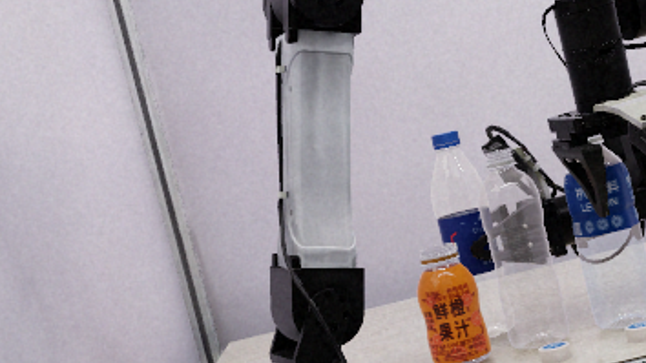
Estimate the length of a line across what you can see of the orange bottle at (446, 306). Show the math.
Actual span ≈ 5.9 cm
Opposite edges: (421, 312), (479, 299)
Span in the image = sqrt((479 - 421)^2 + (312 - 299)^2) = 59 px
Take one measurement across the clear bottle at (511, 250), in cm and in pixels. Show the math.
Actual span ≈ 5.8 cm
Opposite edges: (491, 255), (547, 242)
Span in the image = sqrt((547 - 491)^2 + (255 - 242)^2) = 57 px
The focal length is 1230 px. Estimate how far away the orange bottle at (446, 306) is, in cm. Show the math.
Depth = focal length * actual span / span in the image = 1230 * 5.9 / 59 = 123.0 cm
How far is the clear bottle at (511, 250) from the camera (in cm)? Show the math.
Depth = focal length * actual span / span in the image = 1230 * 5.8 / 57 = 125.2 cm
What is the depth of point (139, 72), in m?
1.732
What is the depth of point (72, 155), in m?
1.322
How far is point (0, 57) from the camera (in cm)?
114.3
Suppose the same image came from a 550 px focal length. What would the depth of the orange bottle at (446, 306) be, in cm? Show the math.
Depth = focal length * actual span / span in the image = 550 * 5.9 / 59 = 55.0 cm
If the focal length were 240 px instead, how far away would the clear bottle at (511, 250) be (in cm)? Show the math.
Depth = focal length * actual span / span in the image = 240 * 5.8 / 57 = 24.4 cm
